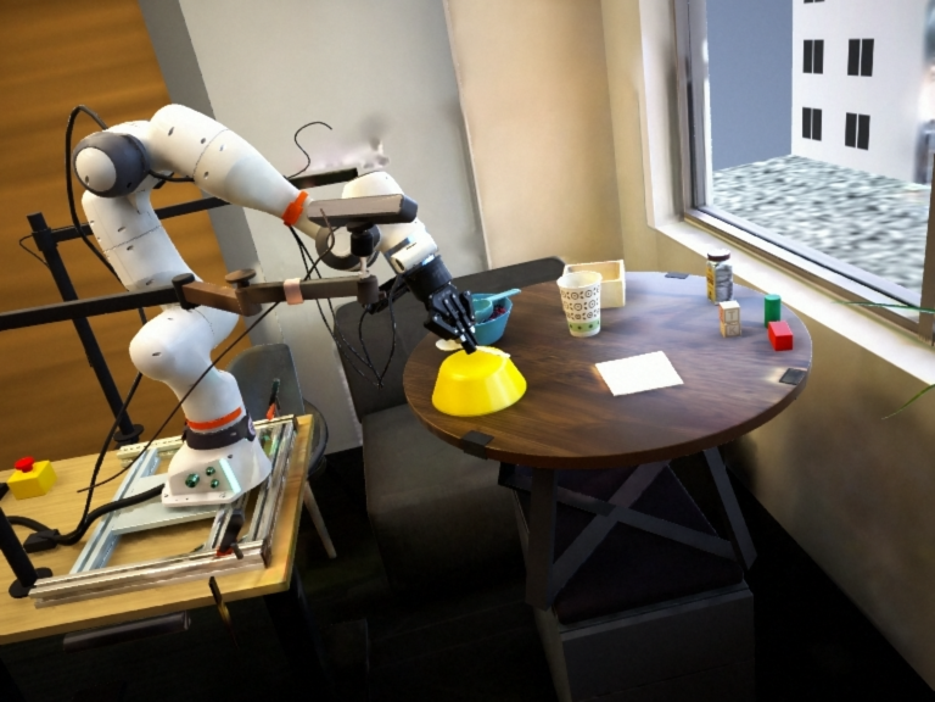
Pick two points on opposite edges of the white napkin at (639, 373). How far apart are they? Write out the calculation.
Real span ≈ 12.2 cm
Edges: (605, 380), (673, 367)
Span in the image = sqrt((673 - 605)^2 + (380 - 367)^2) = 69 px
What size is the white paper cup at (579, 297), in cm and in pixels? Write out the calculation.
Real span ≈ 13.4 cm
Edges: (579, 272), (579, 337)
Span in the image = 337 - 272 = 65 px
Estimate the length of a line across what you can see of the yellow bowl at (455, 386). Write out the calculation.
Real span ≈ 16.1 cm
Edges: (435, 383), (525, 383)
Span in the image = 525 - 435 = 90 px
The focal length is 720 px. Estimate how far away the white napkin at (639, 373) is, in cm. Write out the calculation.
Depth = focal length * real span / span in the image = 720 * 12.2 / 69 = 127.3 cm
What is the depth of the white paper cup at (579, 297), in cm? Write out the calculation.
Depth = focal length * real span / span in the image = 720 * 13.4 / 65 = 148.4 cm
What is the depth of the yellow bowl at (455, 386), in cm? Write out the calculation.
Depth = focal length * real span / span in the image = 720 * 16.1 / 90 = 128.8 cm
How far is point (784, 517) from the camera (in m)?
2.209
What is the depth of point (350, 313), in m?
2.636
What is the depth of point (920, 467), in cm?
153.2
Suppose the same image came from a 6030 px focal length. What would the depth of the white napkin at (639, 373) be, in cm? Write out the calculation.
Depth = focal length * real span / span in the image = 6030 * 12.2 / 69 = 1066.2 cm
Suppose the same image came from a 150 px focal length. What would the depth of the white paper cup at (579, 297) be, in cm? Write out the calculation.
Depth = focal length * real span / span in the image = 150 * 13.4 / 65 = 30.9 cm
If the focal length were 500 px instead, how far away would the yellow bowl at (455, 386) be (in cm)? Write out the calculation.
Depth = focal length * real span / span in the image = 500 * 16.1 / 90 = 89.4 cm
